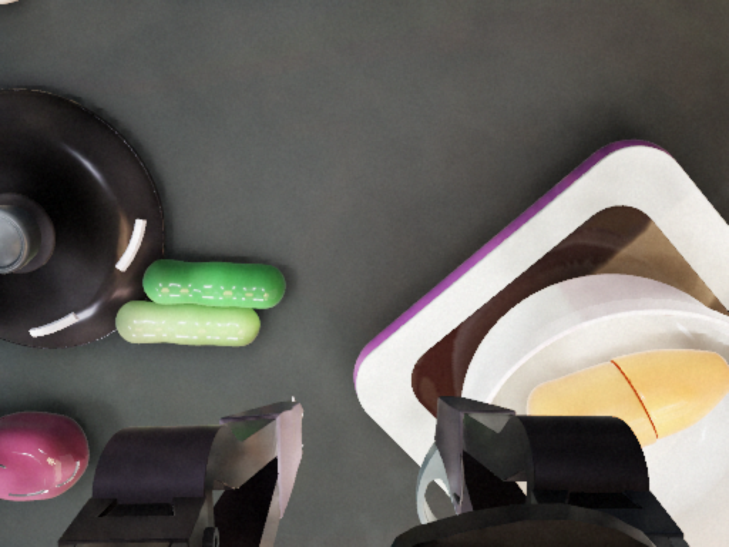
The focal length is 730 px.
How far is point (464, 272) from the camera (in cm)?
28.4
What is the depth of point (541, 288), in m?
0.28
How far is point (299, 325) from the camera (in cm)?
32.5
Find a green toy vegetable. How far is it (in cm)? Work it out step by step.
Position in the image: (266, 278)
Edge pixels: (142, 280), (286, 287)
Size in pixels = √((286 − 142)² + (287 − 280)²) = 144 px
True size ≈ 5.9 cm
Distance from the camera = focal length × true size ÷ size in pixels = 730 × 5.9 ÷ 144 = 29.9 cm
